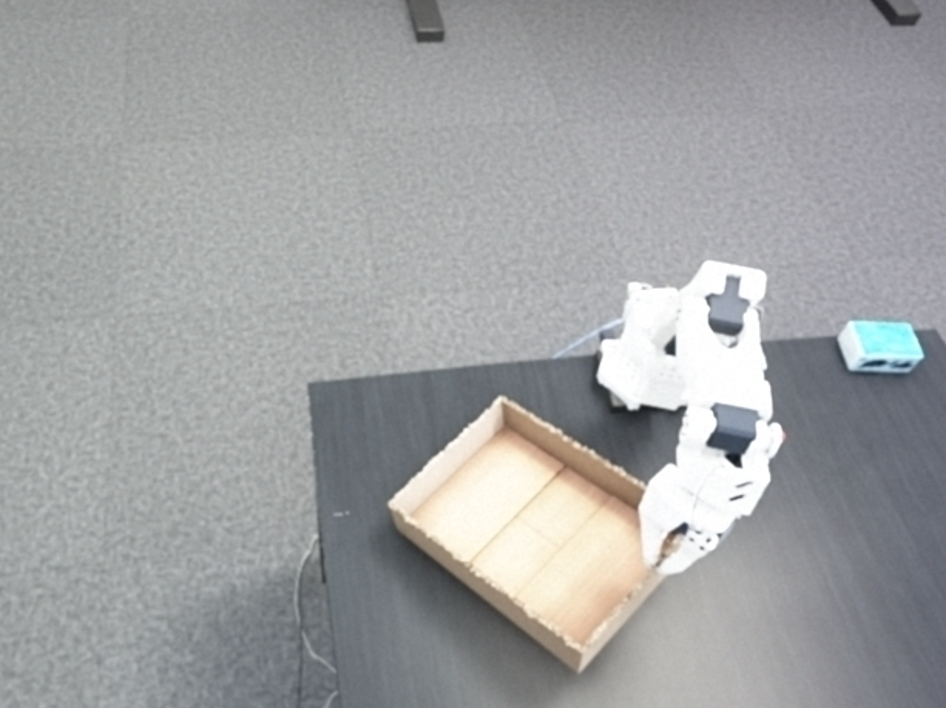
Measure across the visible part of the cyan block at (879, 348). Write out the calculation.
Real size: about 5.6 cm
Edges: (879, 371), (881, 323)
Apparent size = sqrt((881 - 879)^2 + (371 - 323)^2) = 48 px
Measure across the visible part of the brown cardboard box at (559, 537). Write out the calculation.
Real size: about 23.6 cm
Edges: (446, 447), (641, 603)
Apparent size = sqrt((641 - 446)^2 + (603 - 447)^2) = 250 px
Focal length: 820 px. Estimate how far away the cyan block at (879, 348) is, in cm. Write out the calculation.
Distance from the camera = focal length * real size / apparent size = 820 * 5.6 / 48 = 95.7 cm
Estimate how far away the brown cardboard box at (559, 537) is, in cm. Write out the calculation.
Distance from the camera = focal length * real size / apparent size = 820 * 23.6 / 250 = 77.4 cm
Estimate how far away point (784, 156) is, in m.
1.90
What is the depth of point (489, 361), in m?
1.52
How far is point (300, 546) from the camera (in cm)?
129.8
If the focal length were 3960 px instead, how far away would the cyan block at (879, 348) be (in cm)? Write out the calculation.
Distance from the camera = focal length * real size / apparent size = 3960 * 5.6 / 48 = 462.0 cm
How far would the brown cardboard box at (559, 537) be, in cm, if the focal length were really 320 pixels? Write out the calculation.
Distance from the camera = focal length * real size / apparent size = 320 * 23.6 / 250 = 30.2 cm
